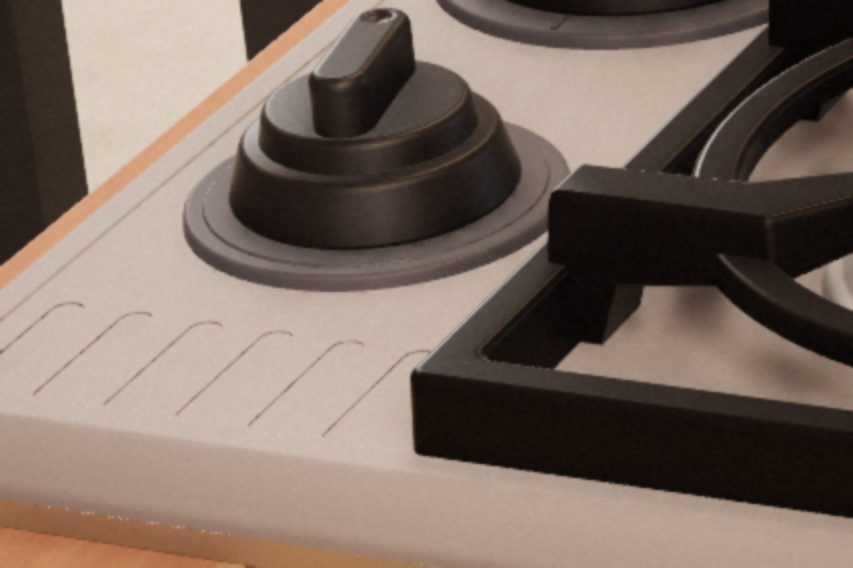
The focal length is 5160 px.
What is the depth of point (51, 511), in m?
0.598
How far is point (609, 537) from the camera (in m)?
0.569
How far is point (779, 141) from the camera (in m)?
0.656
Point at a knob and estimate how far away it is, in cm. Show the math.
Location: (357, 139)
Opposite edges: (288, 243), (462, 77)
Apparent size = √((462 − 288)² + (243 − 77)²) = 240 px
Real size ≈ 3.1 cm
Distance from the camera = focal length × real size ÷ apparent size = 5160 × 3.1 ÷ 240 = 66.7 cm
